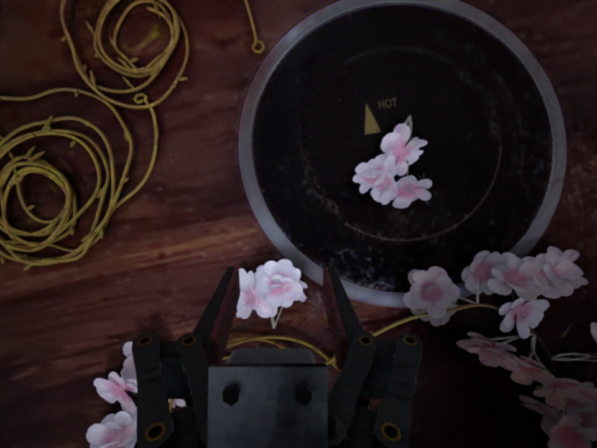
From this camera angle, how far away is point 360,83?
29.5cm

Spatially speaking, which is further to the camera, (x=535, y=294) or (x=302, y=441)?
(x=535, y=294)

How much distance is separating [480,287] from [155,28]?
40.1 centimetres

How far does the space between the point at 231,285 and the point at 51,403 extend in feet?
0.799

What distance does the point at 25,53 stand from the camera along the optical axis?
0.958ft

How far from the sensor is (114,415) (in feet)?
0.823

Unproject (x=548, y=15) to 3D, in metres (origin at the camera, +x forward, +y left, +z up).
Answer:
(0.305, -0.247, 0.208)

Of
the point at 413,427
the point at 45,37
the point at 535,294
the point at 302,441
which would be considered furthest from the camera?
the point at 45,37

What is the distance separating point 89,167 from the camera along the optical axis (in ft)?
0.933

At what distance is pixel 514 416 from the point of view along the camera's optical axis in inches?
10.83

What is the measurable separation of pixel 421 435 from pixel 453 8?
41.1 cm

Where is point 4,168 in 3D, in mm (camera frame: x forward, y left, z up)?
(277, 288, 54)

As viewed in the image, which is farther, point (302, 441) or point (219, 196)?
point (219, 196)

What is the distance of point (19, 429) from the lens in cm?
26.4

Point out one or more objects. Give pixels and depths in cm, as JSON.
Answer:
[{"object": "pink blossom sprigs", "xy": [260, 295], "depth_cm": 25.3}, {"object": "large yellow wire coil", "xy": [3, 179], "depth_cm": 27.4}]

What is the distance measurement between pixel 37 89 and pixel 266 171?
0.249m

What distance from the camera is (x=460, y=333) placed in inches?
11.01

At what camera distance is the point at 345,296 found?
0.173 metres
